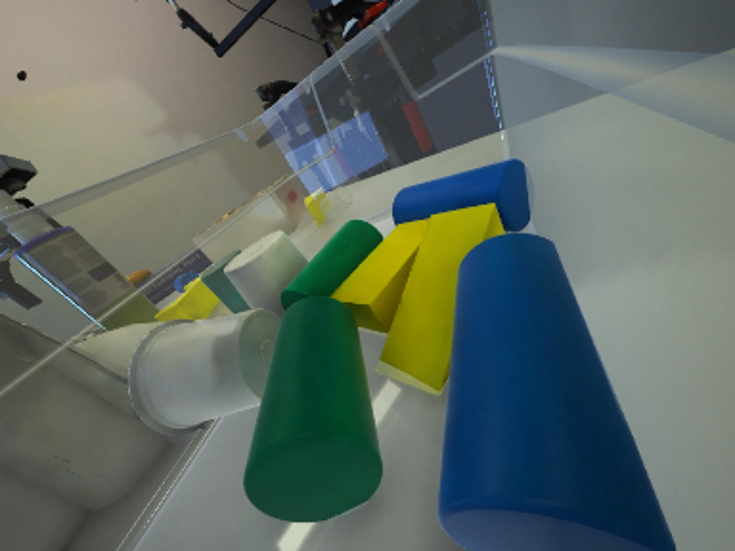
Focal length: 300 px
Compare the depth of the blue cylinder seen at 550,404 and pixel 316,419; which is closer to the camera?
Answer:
the blue cylinder seen at 550,404
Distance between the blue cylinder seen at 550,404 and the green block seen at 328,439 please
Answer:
41 millimetres
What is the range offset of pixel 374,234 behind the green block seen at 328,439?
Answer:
102 millimetres
